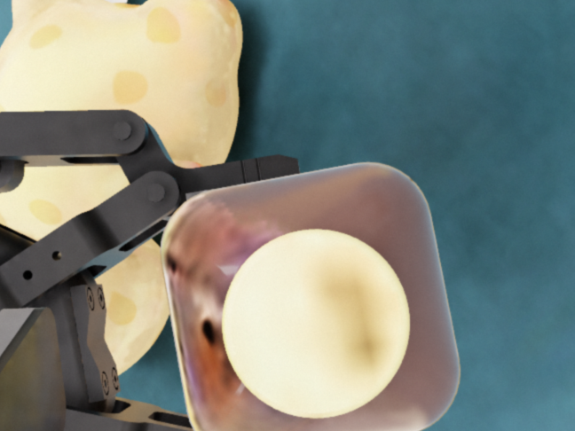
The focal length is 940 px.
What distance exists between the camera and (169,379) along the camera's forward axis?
491mm

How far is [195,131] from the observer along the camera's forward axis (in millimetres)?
419

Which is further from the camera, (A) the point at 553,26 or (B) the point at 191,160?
(B) the point at 191,160

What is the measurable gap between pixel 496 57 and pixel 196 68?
0.430 feet

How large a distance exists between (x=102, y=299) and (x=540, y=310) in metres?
0.183

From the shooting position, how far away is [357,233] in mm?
177

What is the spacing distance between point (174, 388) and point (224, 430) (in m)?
0.311

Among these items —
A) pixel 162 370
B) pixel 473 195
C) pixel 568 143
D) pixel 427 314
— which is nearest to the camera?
pixel 427 314

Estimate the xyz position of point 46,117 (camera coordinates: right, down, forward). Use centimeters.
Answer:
(-6.5, -2.6, 25.3)

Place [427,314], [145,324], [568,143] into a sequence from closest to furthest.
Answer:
[427,314]
[568,143]
[145,324]

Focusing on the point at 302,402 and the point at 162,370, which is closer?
the point at 302,402

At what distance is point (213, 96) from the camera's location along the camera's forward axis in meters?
0.424

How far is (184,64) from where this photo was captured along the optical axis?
0.415m

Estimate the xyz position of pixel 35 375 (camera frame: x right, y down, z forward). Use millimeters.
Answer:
(-37, 23, 137)

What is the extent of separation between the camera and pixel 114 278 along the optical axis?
43.7cm

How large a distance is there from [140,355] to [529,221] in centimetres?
20.4

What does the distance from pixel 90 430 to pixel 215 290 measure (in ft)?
0.276

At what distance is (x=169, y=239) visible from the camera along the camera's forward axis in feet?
0.644

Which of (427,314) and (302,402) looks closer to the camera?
(302,402)

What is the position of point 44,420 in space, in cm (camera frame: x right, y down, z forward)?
(-3.6, 3.1, 14.1)

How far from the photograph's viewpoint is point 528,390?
1.224 ft

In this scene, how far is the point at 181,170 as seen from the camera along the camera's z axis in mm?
256
